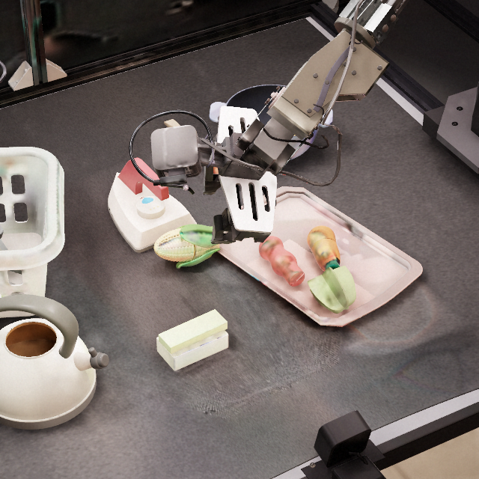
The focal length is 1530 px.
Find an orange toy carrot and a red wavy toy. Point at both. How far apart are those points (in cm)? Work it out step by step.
Orange toy carrot: at (327, 258), depth ≈ 171.7 cm
Red wavy toy: at (280, 260), depth ≈ 171.3 cm
Gap across the image ≈ 5.3 cm
Depth gap = 171.7 - 171.3 = 0.4 cm
Straight-line distance = √(gap across the image² + depth gap²) = √(5.3² + 0.4²) = 5.3 cm
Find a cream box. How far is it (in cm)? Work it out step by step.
Position in the image: (191, 354)
Opposite edges: (160, 354), (228, 347)
Size in the image = √((228 - 160)² + (354 - 347)²) = 68 px
Physical size ≈ 7.4 cm
Distance = focal length × physical size / size in the image = 1530 × 7.4 / 68 = 166.5 cm
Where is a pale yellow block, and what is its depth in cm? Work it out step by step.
Position in the image: (186, 337)
Opposite edges: (162, 345), (223, 318)
Size in the image = √((223 - 162)² + (345 - 318)²) = 67 px
Physical size ≈ 7.3 cm
Distance = focal length × physical size / size in the image = 1530 × 7.3 / 67 = 166.7 cm
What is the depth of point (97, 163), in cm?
189.9
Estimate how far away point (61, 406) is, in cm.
154.3
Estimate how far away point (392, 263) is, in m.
1.75
